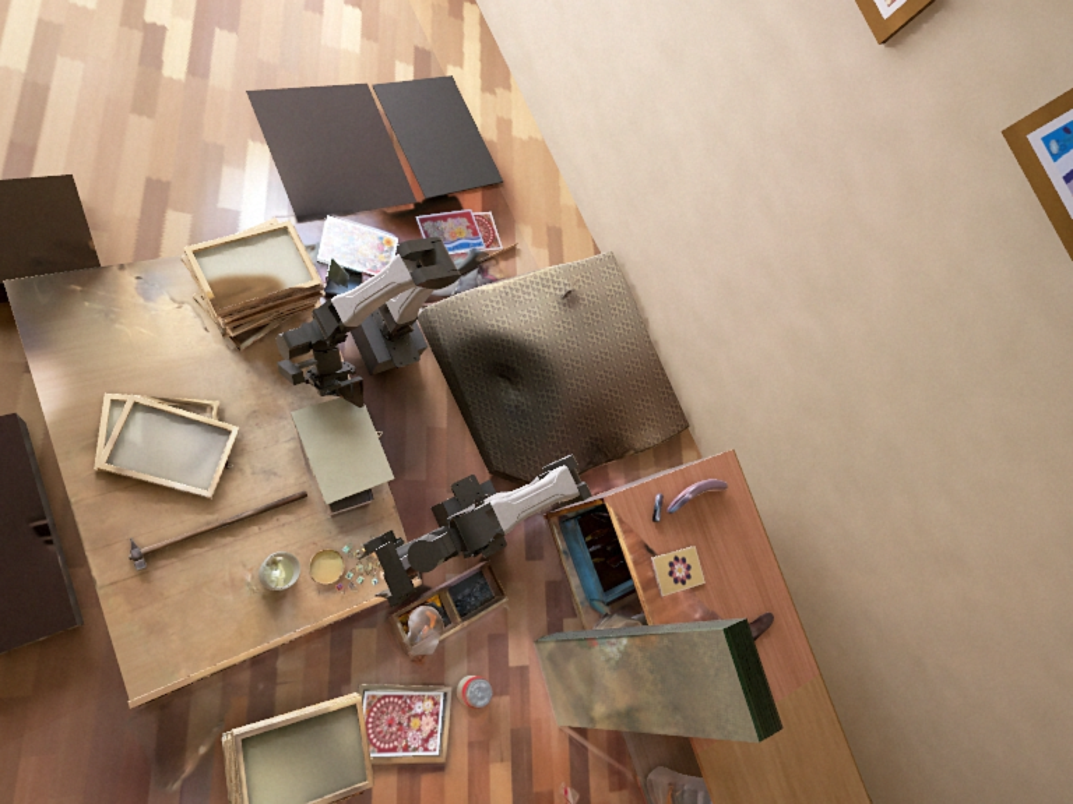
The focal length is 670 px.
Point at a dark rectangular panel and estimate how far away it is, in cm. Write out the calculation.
Location: (319, 143)
Opposite edges: (307, 86), (357, 212)
Size in pixels = √((357 - 307)² + (212 - 86)²) = 136 px
Physical size ≈ 40.4 cm
Depth = focal length × physical size / size in pixels = 670 × 40.4 / 136 = 199.0 cm
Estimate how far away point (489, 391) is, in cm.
183.3
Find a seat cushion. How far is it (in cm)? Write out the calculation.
Location: (574, 360)
Opposite edges: (512, 277), (594, 467)
Size in pixels = √((594 - 512)² + (467 - 277)²) = 207 px
Physical size ≈ 59.7 cm
Depth = focal length × physical size / size in pixels = 670 × 59.7 / 207 = 193.2 cm
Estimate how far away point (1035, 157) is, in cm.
116.8
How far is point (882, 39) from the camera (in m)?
1.300
